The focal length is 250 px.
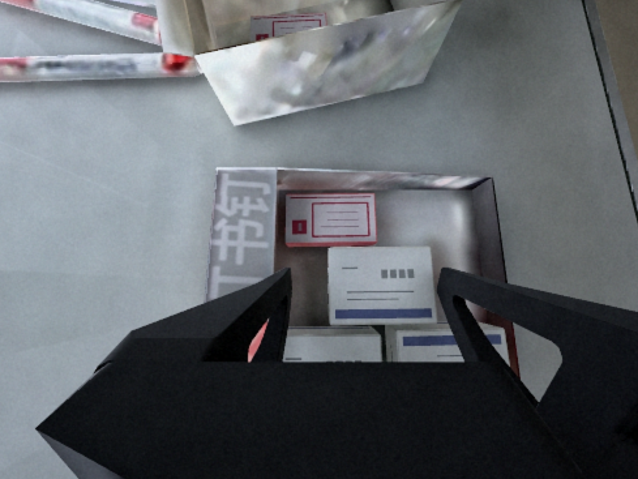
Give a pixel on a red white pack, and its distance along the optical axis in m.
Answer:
(319, 213), 0.144 m

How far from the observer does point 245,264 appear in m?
0.124

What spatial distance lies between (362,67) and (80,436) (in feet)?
0.602

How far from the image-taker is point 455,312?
10.5cm

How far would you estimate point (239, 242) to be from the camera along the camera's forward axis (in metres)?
0.126

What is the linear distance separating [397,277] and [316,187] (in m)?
0.074

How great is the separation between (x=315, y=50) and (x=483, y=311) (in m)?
0.176

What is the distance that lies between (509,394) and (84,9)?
0.984ft

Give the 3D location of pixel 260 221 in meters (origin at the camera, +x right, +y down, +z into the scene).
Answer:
(-0.030, -0.009, 0.128)

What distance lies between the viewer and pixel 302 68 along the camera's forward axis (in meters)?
0.139

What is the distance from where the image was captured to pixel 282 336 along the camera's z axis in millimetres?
100

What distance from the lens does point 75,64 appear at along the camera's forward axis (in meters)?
0.169

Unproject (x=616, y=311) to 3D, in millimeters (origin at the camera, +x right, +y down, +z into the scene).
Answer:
(71, 17, 57)

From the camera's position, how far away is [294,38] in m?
0.122

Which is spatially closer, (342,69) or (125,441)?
(125,441)

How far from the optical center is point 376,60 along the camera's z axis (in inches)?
5.75

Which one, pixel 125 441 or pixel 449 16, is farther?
pixel 449 16

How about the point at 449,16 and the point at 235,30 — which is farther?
the point at 235,30
